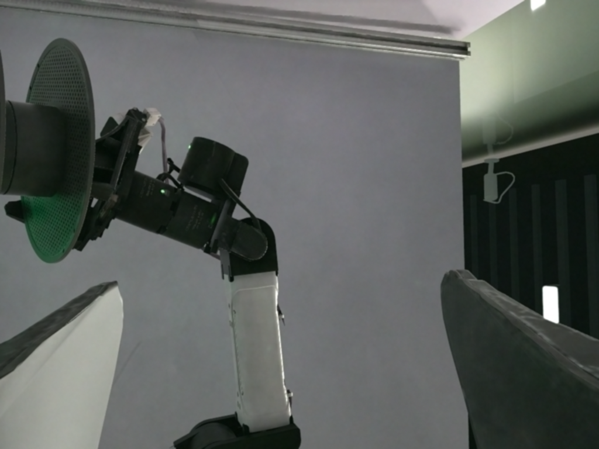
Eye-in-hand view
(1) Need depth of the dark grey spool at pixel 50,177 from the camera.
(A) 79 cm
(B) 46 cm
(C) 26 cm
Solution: B
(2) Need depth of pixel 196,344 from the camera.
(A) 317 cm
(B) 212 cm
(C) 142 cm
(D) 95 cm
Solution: D
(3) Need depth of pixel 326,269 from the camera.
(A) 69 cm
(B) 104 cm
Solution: B
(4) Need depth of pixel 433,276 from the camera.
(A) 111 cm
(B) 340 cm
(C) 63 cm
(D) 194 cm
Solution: A
